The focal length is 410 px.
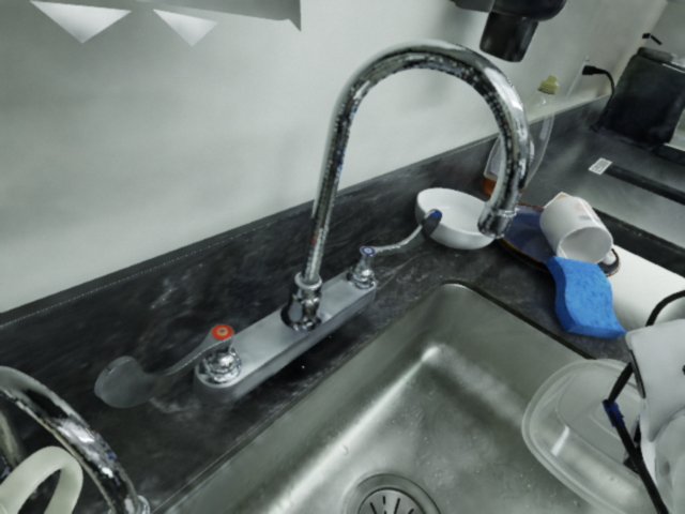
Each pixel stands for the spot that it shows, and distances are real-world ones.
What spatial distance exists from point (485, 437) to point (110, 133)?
551 millimetres

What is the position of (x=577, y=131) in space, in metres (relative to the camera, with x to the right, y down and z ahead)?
(0.855, -0.458, 1.493)

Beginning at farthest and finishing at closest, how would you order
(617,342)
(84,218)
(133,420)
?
(617,342)
(133,420)
(84,218)

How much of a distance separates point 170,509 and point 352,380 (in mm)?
237

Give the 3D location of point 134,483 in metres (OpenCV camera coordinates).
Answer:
(-0.148, 0.161, 0.292)

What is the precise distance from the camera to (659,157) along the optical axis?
1.41 metres

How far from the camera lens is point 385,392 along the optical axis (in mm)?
567

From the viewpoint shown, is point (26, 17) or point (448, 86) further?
point (448, 86)

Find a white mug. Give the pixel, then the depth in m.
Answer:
(558, 223), 0.653 m

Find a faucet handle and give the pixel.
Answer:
(430, 226)

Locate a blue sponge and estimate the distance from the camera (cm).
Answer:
[587, 298], 54.5 cm

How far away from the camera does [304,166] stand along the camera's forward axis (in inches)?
16.67

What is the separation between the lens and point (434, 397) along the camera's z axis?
58.7cm

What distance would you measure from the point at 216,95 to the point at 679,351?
353 millimetres

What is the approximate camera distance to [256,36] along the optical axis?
302 mm

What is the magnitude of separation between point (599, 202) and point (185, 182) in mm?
946

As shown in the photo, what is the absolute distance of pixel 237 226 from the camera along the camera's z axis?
0.39 meters

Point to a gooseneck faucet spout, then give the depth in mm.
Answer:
(501, 99), 243 mm

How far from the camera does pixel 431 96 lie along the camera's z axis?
558 mm

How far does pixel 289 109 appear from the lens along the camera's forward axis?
0.37m
